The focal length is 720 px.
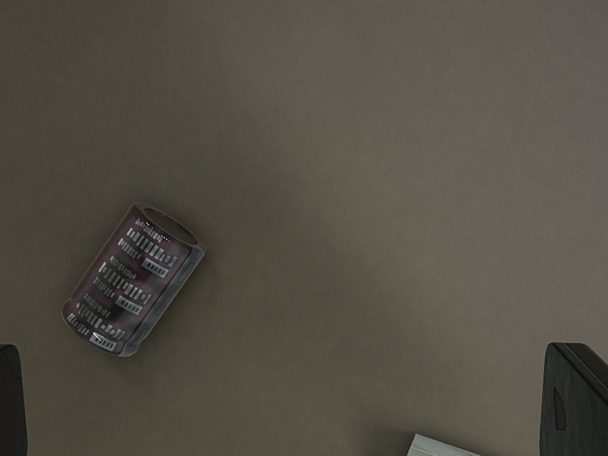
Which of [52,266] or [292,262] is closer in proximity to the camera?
[292,262]

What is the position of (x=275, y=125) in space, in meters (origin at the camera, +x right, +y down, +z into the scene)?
(-0.010, -0.037, 0.259)

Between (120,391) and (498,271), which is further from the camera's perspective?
(120,391)

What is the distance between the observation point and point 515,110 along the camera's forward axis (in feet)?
0.790

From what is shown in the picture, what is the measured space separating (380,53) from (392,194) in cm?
4.9

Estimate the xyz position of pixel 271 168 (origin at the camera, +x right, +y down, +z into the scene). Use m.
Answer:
(-0.012, -0.021, 0.259)

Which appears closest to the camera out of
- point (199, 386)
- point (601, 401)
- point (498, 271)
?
point (601, 401)

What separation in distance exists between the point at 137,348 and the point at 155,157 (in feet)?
0.230

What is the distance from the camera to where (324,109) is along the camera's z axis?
0.837 feet

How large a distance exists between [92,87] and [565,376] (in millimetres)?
220

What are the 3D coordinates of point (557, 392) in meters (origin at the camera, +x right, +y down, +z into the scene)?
(0.039, 0.025, 0.109)

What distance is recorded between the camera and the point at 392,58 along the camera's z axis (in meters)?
0.251

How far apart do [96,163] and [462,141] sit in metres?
0.135

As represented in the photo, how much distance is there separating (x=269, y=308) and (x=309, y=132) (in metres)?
0.064

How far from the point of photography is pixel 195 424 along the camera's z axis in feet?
0.859

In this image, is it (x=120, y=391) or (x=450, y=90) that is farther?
(x=120, y=391)

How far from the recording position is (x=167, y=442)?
0.264m

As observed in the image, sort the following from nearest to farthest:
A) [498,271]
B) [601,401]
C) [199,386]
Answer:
[601,401] < [498,271] < [199,386]

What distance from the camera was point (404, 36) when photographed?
0.250 metres

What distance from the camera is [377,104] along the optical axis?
25.1cm

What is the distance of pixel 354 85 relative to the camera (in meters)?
0.253

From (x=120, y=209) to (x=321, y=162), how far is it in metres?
0.078

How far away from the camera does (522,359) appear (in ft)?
0.778
